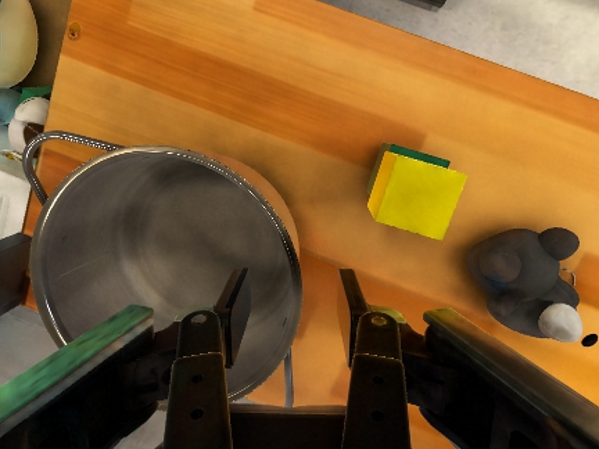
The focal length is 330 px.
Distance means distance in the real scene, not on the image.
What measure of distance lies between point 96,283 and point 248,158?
113mm

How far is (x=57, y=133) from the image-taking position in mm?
142

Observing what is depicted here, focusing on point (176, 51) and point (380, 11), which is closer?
point (176, 51)

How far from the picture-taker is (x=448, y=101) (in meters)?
0.178

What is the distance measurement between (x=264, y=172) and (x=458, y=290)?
0.137 meters

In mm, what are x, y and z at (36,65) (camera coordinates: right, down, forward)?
(-243, -148, 286)

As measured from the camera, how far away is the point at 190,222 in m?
0.208

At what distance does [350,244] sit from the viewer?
0.206m

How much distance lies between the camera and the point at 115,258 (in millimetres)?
210

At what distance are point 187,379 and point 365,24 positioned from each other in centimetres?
18.1

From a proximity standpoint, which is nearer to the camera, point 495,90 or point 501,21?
point 495,90

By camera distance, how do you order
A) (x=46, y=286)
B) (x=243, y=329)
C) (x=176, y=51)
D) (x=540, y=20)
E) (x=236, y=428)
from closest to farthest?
(x=236, y=428) < (x=243, y=329) < (x=46, y=286) < (x=176, y=51) < (x=540, y=20)

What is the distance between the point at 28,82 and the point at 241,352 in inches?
12.58

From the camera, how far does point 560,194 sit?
18.8cm

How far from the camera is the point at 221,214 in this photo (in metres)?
0.205

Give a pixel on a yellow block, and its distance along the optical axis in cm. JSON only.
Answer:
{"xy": [402, 204], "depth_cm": 13.7}

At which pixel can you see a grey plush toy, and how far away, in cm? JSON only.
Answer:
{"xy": [544, 305], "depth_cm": 17.5}

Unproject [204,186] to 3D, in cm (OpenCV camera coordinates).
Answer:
(-5.9, -2.5, 20.1)

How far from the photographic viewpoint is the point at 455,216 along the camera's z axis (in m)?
0.196
